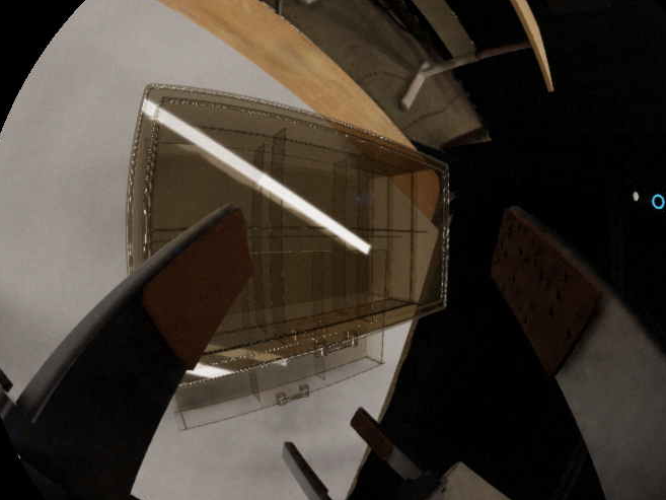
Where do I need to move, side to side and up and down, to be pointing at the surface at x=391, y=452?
Right by 1.8 centimetres / down by 19.5 centimetres
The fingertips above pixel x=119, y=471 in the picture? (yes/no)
Yes
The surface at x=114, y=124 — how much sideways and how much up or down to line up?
Left by 18.7 centimetres / up by 6.9 centimetres
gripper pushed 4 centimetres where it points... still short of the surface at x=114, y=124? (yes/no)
Yes
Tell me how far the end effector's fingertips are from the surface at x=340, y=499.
41.8 centimetres
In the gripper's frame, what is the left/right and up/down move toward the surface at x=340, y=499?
Left by 4.6 centimetres / down by 41.6 centimetres
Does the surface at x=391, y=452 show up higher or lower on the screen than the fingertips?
Lower
